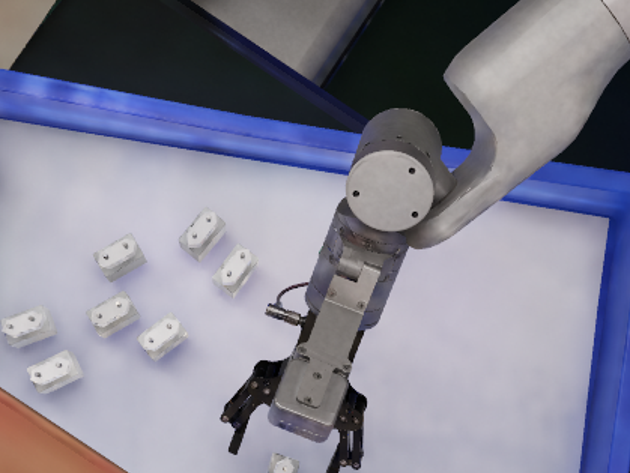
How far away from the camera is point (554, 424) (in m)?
1.25

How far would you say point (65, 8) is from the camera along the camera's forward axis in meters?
1.28

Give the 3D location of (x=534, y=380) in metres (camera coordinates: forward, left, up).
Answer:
(1.256, -0.190, -0.125)

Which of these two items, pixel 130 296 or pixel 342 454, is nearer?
pixel 342 454

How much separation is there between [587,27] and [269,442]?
0.48m

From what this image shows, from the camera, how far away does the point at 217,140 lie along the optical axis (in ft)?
4.00

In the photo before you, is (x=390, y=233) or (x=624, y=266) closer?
(x=390, y=233)

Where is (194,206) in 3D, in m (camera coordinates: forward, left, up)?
(1.258, 0.104, 0.026)

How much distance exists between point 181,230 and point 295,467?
23.0 centimetres

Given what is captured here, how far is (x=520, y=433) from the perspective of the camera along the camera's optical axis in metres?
1.25

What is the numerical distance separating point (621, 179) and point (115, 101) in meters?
0.42

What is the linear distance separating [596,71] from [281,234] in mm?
387

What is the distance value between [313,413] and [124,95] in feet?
1.24

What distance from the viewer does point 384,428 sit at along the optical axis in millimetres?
1243

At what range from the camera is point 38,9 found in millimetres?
1272

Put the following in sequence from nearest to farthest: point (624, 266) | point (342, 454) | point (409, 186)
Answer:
point (409, 186)
point (342, 454)
point (624, 266)

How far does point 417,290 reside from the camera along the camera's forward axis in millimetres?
1260

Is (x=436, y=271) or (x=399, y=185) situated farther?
(x=436, y=271)

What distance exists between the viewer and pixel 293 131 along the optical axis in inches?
46.88

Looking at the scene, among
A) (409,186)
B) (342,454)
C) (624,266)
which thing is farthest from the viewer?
(624,266)

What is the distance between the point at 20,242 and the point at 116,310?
12.8cm

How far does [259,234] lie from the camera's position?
4.128 feet

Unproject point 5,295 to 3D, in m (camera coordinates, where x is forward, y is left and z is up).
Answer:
(1.239, 0.266, -0.050)
